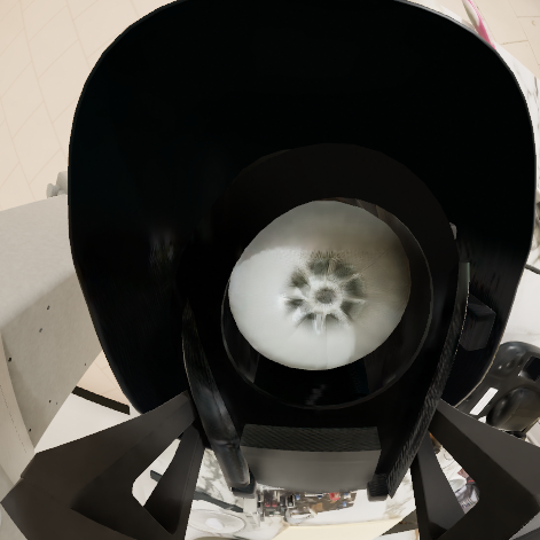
Prompt: From where the camera sits, does the point at column 280, row 134 lie nearer than the black plastic housing at column 270, row 436? Return JSON.
Response: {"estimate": false}

Prompt: Say which is nearer to the lens: the point at column 522, row 217 or the point at column 531, row 421. Return JSON.
Response: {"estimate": "point at column 522, row 217"}

Prompt: What's the depth to the point at column 96, row 99, in inches? Return JSON.
Response: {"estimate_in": 3.0}

